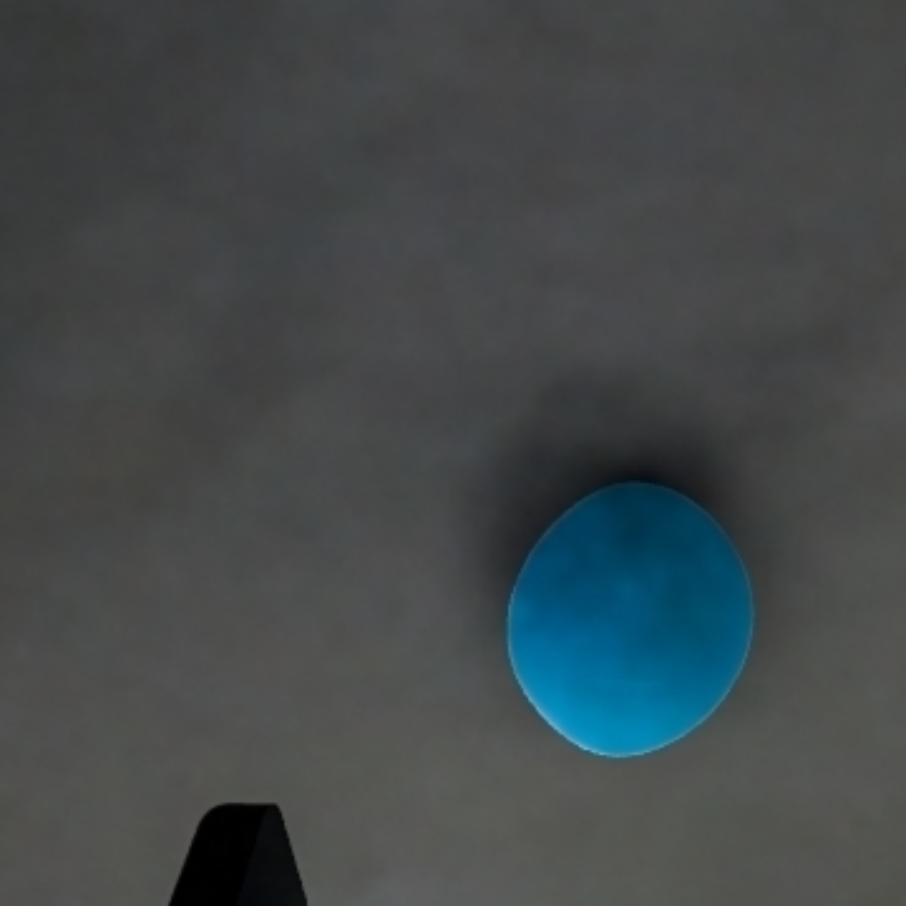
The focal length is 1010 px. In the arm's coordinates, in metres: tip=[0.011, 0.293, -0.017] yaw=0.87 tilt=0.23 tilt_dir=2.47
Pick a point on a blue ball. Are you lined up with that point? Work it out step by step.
Blue ball: pixel (658, 627)
Spot straight below the gripper: (614, 701)
Offset right in the image ≈ 0.005 m
Offset up in the image ≈ 0.010 m
Image right, in the arm's axes = (cos(yaw), sin(yaw)) = (cos(0.87), sin(0.87)) = (0.645, 0.764)
Image up, in the arm's axes = (-sin(yaw), cos(yaw)) = (-0.764, 0.645)
Move = offset right · image right + offset up · image up = 0.005 · (0.645, 0.764) + 0.010 · (-0.764, 0.645) = (-0.004, 0.010) m
Target = tip + move = (0.011, 0.293) + (-0.004, 0.010) = (0.007, 0.303) m
Length of the move = √((-0.004)² + 0.010²) = 0.011 m
Lined up (within 0.02 m)? 0.011 < 0.02, so yes
